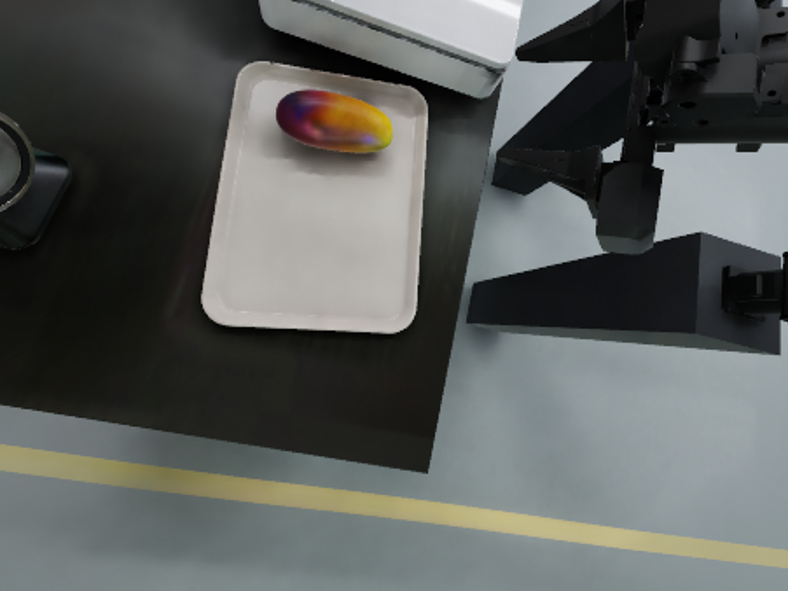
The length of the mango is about 13.0 centimetres.
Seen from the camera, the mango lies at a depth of 44.1 centimetres.
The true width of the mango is 6.2 centimetres.
